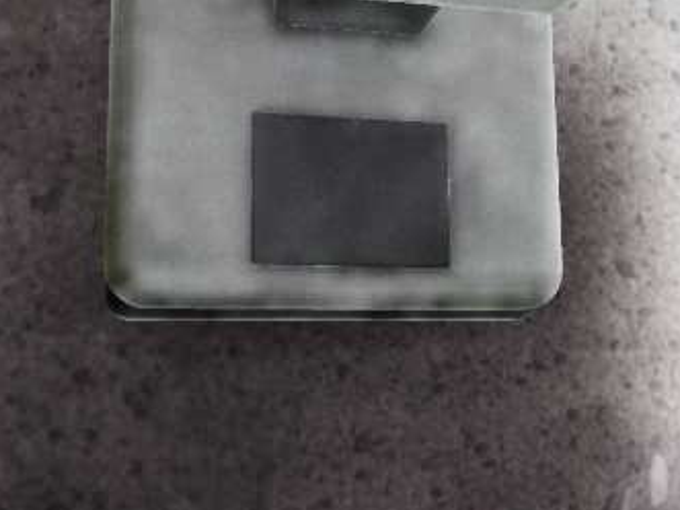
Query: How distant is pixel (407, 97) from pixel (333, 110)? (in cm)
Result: about 7.9cm
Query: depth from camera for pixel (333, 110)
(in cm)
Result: about 73.9cm
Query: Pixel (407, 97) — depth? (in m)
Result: about 0.757m
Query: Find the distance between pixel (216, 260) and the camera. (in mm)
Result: about 695mm
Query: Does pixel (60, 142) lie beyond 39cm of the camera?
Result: yes
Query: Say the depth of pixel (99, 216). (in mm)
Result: about 871mm
